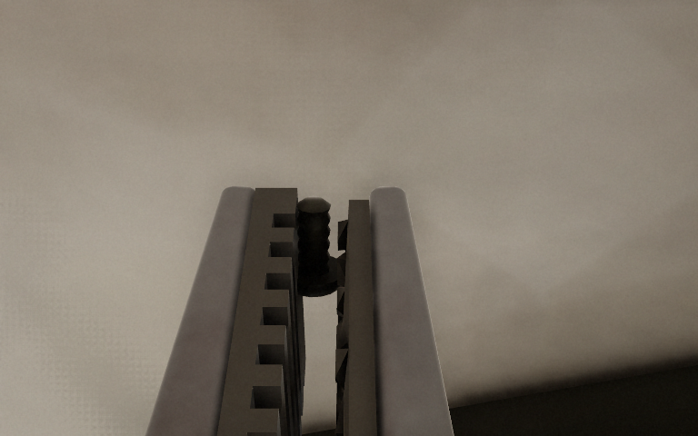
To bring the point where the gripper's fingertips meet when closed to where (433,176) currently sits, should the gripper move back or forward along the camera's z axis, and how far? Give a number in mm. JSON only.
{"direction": "forward", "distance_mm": 24}

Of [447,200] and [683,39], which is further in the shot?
[447,200]

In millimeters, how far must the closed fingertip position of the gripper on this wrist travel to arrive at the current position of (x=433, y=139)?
30

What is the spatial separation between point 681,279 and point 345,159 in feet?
0.162

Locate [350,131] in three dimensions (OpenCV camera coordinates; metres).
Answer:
(0.000, -0.011, 0.106)

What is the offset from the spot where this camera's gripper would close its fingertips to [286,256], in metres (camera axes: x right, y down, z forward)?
(-0.002, -0.003, -0.013)

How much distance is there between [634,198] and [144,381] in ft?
0.324

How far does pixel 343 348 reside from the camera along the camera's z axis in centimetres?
6.7

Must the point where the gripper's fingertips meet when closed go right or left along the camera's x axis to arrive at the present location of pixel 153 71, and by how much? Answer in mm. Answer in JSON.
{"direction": "left", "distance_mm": 22}

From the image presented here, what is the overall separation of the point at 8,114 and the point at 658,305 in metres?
0.098

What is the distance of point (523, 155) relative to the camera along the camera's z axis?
0.103 metres

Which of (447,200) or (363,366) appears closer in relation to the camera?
(363,366)

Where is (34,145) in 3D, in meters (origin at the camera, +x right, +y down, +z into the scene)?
(-0.046, -0.011, 0.119)

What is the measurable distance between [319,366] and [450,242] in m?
0.040

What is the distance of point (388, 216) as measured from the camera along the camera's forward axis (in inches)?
2.87

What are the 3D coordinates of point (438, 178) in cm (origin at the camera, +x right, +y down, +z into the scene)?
(1.2, -0.5, 10.8)

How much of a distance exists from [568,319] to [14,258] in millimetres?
92

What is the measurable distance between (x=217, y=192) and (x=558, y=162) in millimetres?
49

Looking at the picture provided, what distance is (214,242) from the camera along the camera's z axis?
7.0 cm

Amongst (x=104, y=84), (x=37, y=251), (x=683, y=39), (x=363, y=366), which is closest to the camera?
(x=363, y=366)

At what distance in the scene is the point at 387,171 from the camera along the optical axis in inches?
4.28

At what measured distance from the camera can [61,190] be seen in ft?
0.407

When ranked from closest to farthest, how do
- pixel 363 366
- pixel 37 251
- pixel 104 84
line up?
pixel 363 366, pixel 104 84, pixel 37 251

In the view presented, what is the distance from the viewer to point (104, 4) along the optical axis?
0.328 feet

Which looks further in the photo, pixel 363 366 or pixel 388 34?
pixel 388 34

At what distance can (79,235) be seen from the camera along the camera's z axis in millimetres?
130

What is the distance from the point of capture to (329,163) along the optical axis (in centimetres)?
11.0
